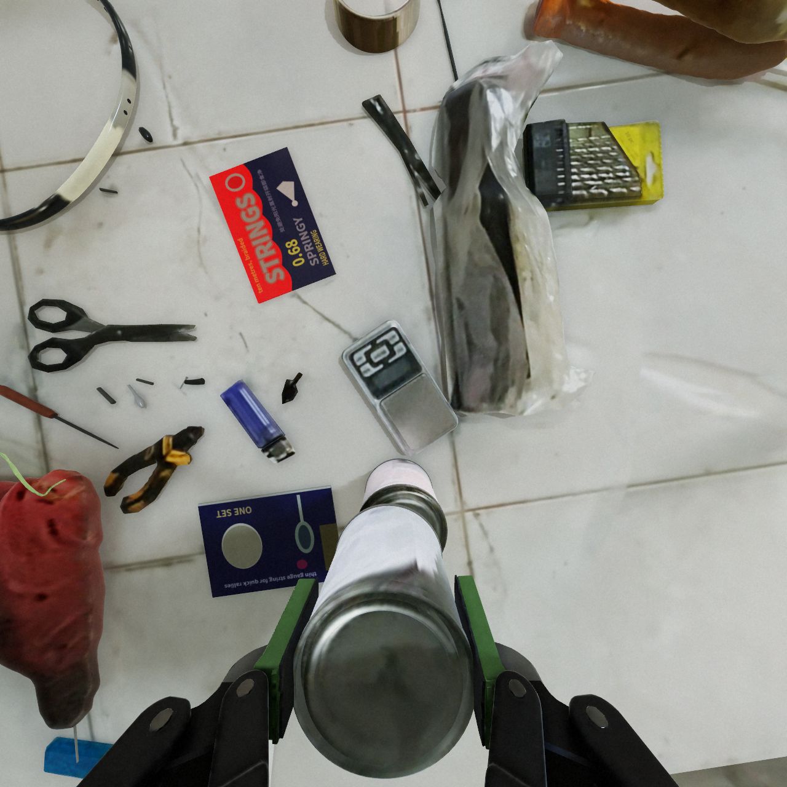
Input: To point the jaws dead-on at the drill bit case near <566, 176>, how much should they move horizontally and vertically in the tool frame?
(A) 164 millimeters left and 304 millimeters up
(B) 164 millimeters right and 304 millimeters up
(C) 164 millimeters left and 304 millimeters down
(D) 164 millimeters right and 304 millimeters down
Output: B
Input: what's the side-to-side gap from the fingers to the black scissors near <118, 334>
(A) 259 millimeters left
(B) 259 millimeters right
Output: A
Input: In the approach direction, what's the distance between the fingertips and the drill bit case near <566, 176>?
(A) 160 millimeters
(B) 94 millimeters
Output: B
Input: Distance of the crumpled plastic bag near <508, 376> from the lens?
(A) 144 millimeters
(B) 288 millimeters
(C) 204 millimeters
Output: C
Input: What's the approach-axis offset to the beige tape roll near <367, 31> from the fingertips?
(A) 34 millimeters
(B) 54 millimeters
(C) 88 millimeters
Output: C
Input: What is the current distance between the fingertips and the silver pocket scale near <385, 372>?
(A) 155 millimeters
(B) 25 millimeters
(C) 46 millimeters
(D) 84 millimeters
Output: A
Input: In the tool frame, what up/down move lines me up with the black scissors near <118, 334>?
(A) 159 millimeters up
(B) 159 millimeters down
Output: A
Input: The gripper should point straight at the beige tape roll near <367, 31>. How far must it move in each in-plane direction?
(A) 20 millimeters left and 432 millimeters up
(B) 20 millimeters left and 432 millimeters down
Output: A
